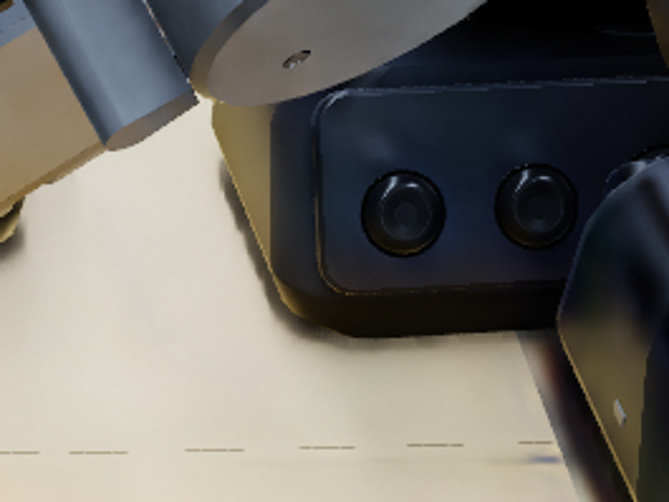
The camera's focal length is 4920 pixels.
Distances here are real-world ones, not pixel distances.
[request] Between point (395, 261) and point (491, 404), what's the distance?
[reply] roughly 0.05 m
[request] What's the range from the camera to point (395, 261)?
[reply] roughly 1.27 m
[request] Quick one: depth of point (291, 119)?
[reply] roughly 1.27 m
